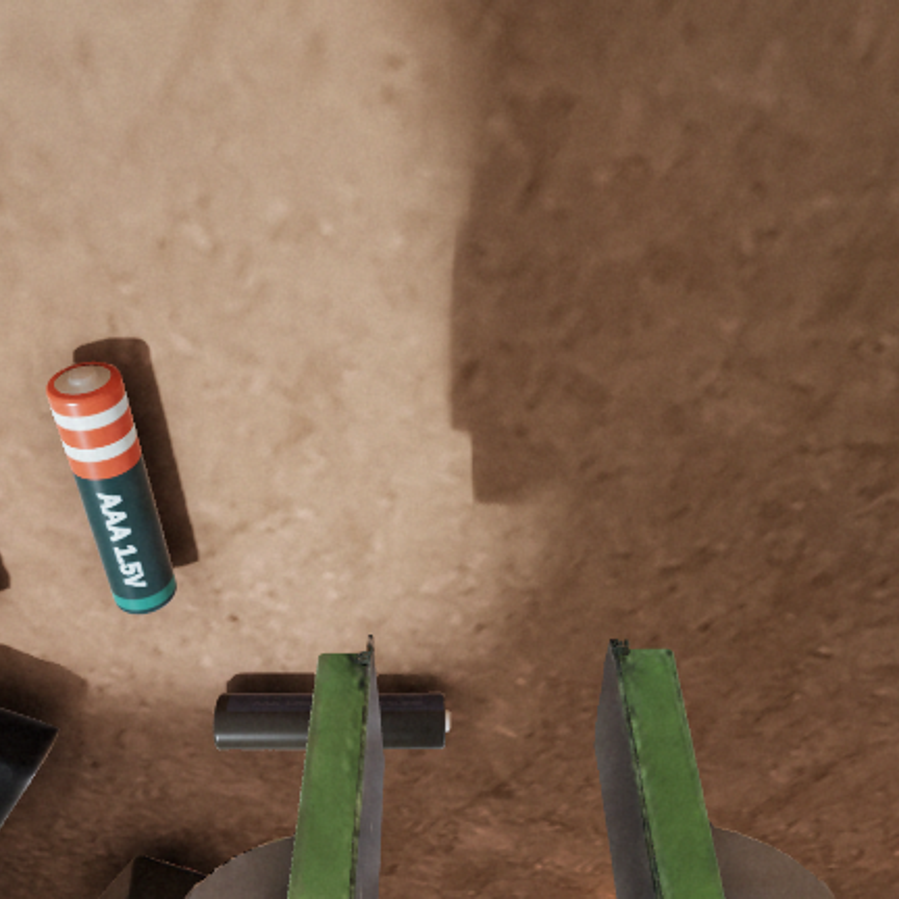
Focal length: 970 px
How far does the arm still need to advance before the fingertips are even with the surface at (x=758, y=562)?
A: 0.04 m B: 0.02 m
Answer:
A
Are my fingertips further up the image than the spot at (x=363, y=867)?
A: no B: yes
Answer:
B
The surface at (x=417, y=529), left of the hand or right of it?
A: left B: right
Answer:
A
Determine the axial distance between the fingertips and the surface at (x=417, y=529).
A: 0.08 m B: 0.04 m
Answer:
B
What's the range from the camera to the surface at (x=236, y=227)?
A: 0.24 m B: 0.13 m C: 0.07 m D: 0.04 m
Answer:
B
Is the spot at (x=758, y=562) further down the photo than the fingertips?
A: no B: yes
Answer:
A
